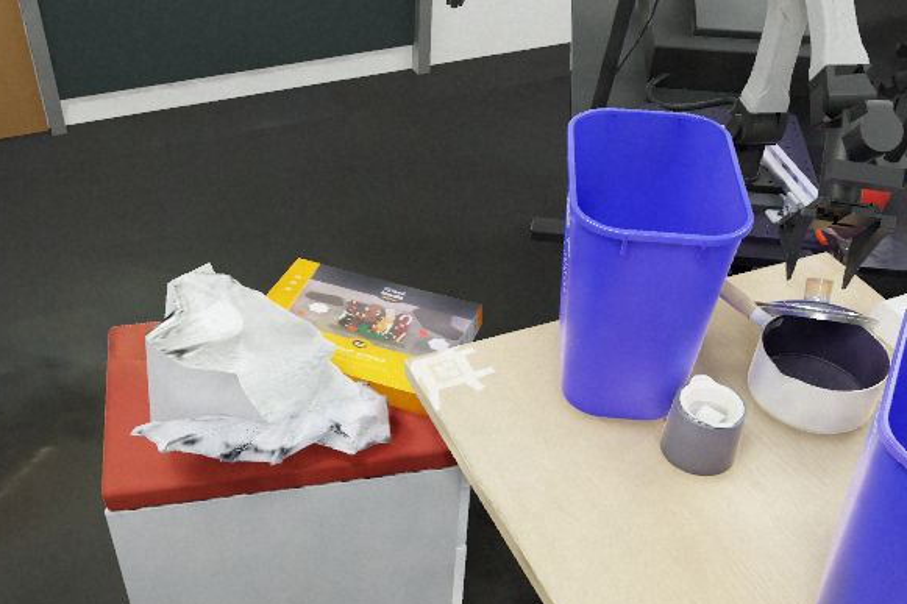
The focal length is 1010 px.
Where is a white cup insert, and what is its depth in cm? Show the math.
Location: (715, 400)
Edges: (684, 388), (738, 419)
Size in the image = √((738 - 684)² + (419 - 388)²) = 62 px
Actual size ≈ 7.4 cm
Depth = focal length × actual size / size in the image = 1010 × 7.4 / 62 = 120.5 cm
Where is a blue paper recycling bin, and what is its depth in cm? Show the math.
Location: (639, 227)
Edges: (650, 421), (663, 111)
Size in the image = √((663 - 650)² + (421 - 111)²) = 310 px
Actual size ≈ 40.3 cm
Depth = focal length × actual size / size in the image = 1010 × 40.3 / 310 = 131.3 cm
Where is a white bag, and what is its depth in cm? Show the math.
Location: (222, 403)
Edges: (256, 461), (281, 307)
Size in the image = √((281 - 256)² + (461 - 307)²) = 156 px
Actual size ≈ 21.9 cm
Depth = focal length × actual size / size in the image = 1010 × 21.9 / 156 = 141.8 cm
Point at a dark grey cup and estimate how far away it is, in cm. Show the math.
Location: (717, 458)
Edges: (666, 420), (741, 439)
Size in the image = √((741 - 666)² + (439 - 420)²) = 77 px
Actual size ≈ 9.0 cm
Depth = focal length × actual size / size in the image = 1010 × 9.0 / 77 = 118.1 cm
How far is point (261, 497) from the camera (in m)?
1.525
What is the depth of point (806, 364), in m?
1.403
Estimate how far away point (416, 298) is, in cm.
173.7
